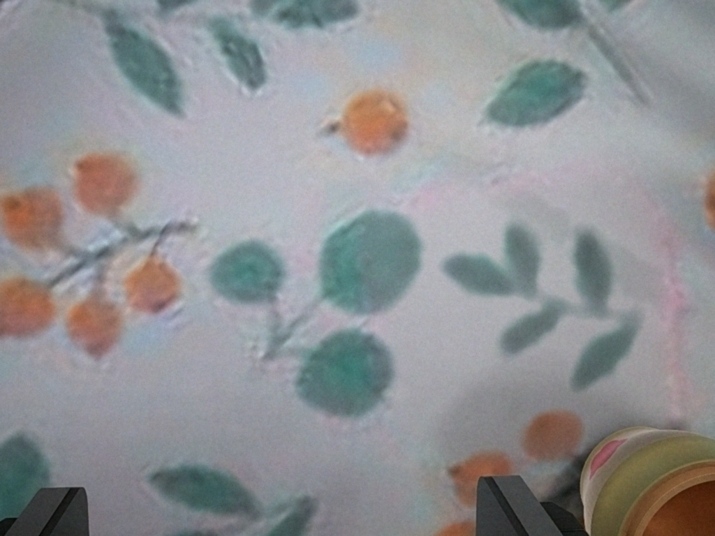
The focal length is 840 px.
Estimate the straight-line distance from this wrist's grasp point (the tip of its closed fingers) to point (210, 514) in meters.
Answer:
0.143

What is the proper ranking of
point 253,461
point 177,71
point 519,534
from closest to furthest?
1. point 519,534
2. point 177,71
3. point 253,461

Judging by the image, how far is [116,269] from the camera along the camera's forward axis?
0.877 feet

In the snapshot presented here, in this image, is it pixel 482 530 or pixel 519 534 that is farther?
pixel 482 530

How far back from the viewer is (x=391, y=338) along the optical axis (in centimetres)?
27.8

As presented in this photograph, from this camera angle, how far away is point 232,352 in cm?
27.4

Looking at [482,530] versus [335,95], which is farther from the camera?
[335,95]

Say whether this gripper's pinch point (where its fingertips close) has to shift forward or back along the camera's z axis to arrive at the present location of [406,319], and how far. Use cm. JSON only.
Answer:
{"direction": "forward", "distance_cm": 13.0}

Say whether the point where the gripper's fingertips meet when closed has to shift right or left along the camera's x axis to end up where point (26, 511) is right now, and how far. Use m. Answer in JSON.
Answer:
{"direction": "left", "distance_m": 0.039}

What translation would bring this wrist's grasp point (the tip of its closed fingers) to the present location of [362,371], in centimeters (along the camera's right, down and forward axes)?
(1.4, -1.2, 13.1)

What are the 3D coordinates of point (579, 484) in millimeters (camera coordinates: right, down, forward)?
(77, 75, 292)

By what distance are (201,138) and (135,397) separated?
8.7 centimetres

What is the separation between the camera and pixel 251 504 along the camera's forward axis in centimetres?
28.3

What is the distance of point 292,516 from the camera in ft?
0.933

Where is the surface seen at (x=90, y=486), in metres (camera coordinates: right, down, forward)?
(-0.088, 0.072, 0.277)

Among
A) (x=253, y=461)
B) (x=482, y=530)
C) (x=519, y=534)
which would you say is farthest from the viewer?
(x=253, y=461)

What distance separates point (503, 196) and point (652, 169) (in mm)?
50

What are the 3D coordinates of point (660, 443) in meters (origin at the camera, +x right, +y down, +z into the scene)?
(0.092, 0.053, 0.252)

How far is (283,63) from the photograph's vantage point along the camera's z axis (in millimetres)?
262

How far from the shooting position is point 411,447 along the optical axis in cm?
28.5

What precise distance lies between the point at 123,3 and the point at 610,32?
154 millimetres

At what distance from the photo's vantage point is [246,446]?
0.279 m

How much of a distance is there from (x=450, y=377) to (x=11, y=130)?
0.161m

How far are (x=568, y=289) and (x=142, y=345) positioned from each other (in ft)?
0.467

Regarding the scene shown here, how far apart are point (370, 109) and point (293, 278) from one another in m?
0.060

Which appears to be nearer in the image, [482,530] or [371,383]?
[482,530]

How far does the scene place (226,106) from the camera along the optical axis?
263 mm
